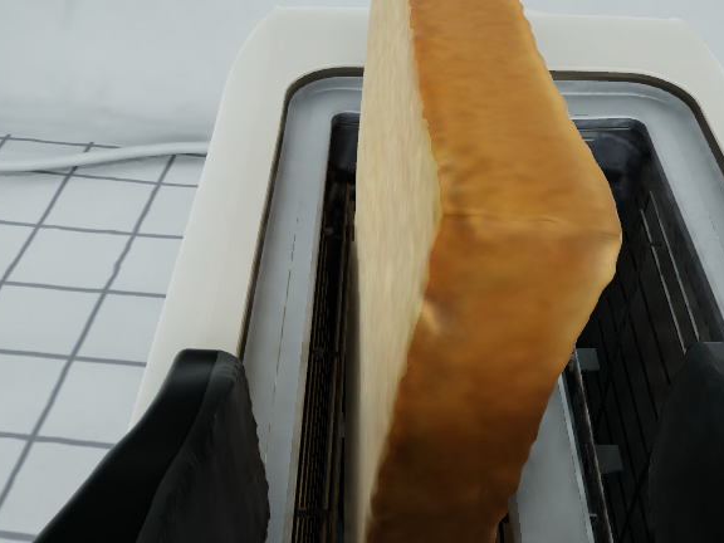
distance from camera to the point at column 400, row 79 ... 11 cm.
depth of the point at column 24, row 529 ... 29 cm.
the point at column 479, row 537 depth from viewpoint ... 11 cm.
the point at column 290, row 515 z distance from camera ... 12 cm.
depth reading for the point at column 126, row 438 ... 7 cm.
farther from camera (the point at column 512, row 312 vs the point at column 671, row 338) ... The point at column 671, row 338.
